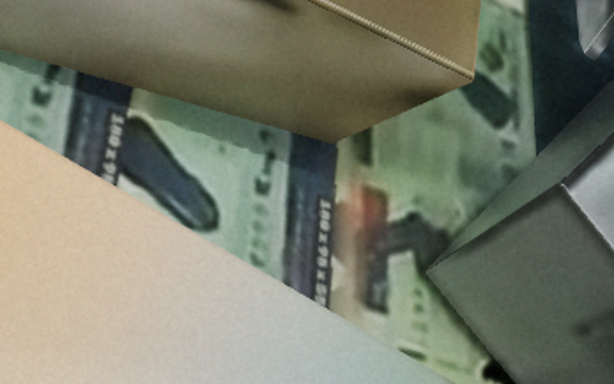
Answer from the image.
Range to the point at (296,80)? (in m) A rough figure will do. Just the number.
0.35
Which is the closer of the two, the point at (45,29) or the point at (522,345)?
point at (45,29)
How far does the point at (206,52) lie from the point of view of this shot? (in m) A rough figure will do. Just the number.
0.33
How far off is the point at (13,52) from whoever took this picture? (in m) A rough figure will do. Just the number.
0.35
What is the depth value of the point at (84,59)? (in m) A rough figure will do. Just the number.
0.35
